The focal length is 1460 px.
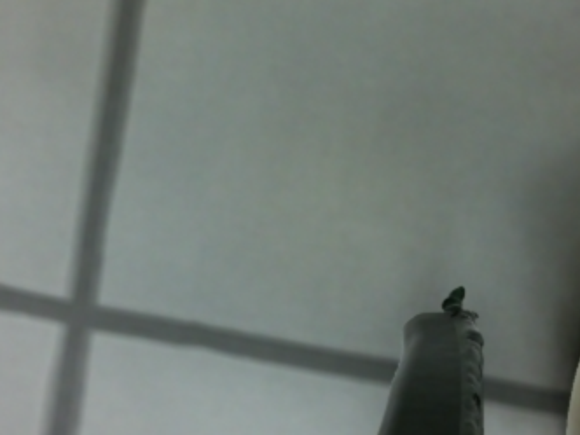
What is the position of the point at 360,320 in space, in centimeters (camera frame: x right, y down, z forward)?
(0.6, 0.9, 13.4)

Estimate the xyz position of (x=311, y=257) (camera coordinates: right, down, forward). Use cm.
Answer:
(0.2, 0.4, 13.3)

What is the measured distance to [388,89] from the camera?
0.430 ft

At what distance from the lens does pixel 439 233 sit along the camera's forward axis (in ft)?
0.436

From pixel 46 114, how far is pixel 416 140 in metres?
0.034

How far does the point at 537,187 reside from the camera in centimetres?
13.2

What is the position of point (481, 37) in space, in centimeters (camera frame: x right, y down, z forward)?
(1.7, -1.6, 13.0)

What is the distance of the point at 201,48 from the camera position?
131mm

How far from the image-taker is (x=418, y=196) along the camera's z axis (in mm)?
132

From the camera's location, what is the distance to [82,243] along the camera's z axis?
0.134 metres

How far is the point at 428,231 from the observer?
0.133 metres

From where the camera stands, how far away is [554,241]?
0.435ft

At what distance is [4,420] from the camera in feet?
0.448
